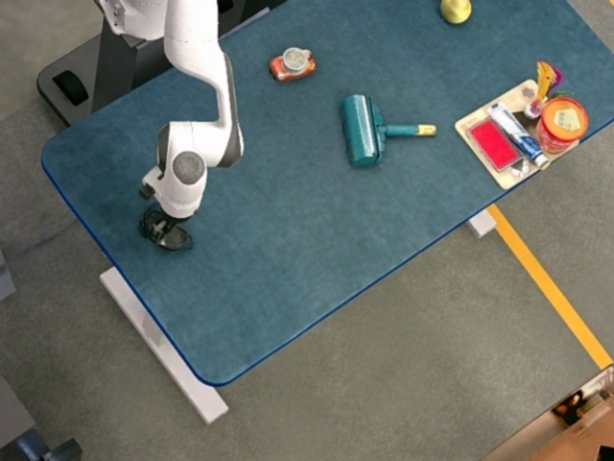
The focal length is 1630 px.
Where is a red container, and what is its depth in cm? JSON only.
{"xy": [552, 149], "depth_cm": 402.9}
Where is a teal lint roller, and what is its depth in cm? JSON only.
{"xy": [362, 154], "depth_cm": 389.8}
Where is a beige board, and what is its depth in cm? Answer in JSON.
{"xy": [514, 175], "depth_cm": 401.4}
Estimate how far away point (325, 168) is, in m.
3.92
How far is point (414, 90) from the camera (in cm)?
405.4
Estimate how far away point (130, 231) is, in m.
3.75
